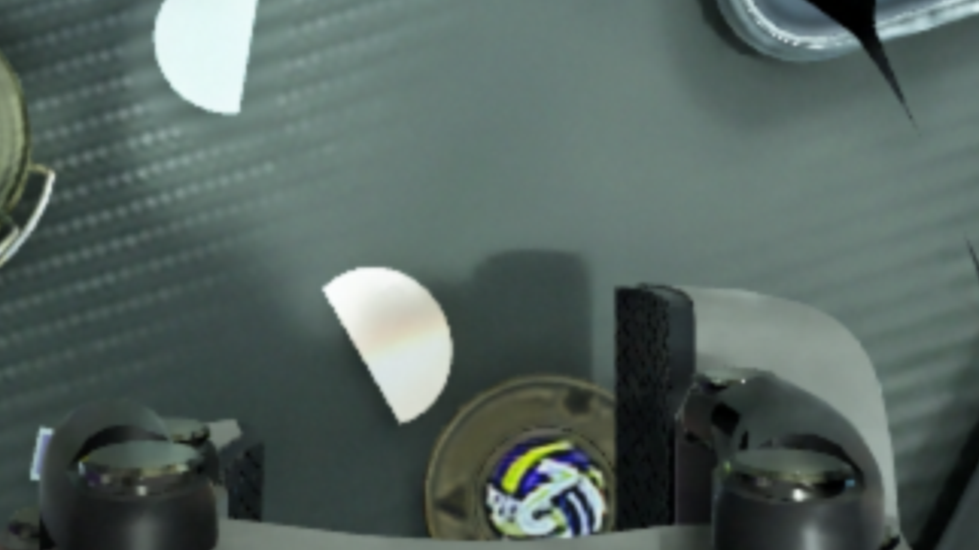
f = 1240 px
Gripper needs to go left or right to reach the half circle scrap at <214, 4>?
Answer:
I'd say left.
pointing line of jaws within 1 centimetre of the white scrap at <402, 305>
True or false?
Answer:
False.
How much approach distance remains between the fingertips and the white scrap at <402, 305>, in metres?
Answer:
Around 0.023 metres forward.
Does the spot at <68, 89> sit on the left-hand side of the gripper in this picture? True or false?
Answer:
True.
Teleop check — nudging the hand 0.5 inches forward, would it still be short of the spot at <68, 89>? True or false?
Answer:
True.
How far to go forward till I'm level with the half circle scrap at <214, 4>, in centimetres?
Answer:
2.3 centimetres in the pointing direction.
